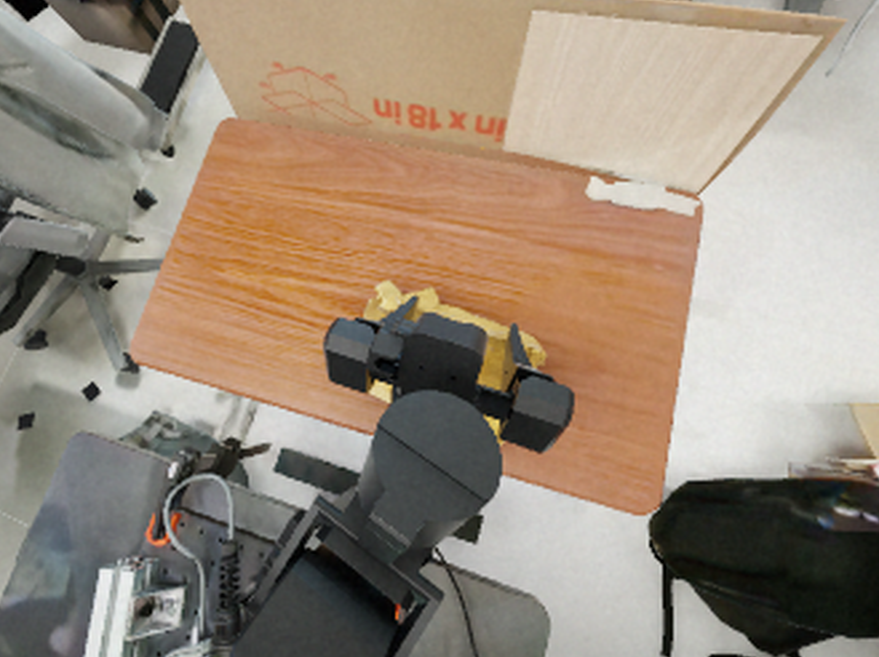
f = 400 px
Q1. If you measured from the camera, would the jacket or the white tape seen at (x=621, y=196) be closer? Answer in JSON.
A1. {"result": "white tape"}

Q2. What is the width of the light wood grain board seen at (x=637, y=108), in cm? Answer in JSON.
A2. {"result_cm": 15.3}

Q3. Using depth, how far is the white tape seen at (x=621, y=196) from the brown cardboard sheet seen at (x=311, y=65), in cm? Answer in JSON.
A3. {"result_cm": 37.6}

